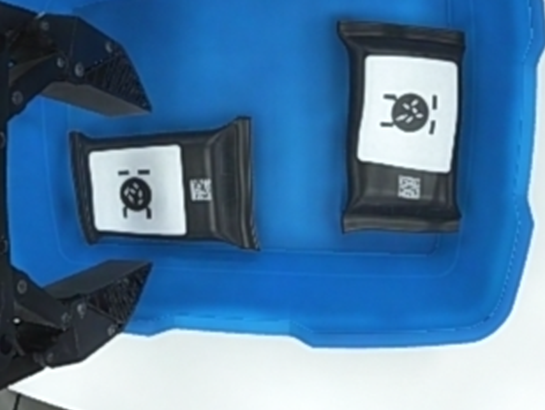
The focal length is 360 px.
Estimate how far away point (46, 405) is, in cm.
141.0
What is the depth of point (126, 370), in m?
0.304
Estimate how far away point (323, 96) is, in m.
0.215
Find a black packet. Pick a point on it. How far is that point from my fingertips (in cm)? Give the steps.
Where the fingertips would meet: pixel (137, 187), depth ≈ 19.0 cm
Black packet: pixel (152, 205), depth ≈ 21.8 cm
Ahead = object depth - fingertip depth = 21.8 - 19.0 = 2.8 cm
Right of the fingertips ≈ -0.1 cm
Down from the fingertips ≈ 0.8 cm
Distance = sqrt(ahead^2 + right^2 + down^2) = sqrt(2.8^2 + (-0.1)^2 + 0.8^2) = 2.9 cm
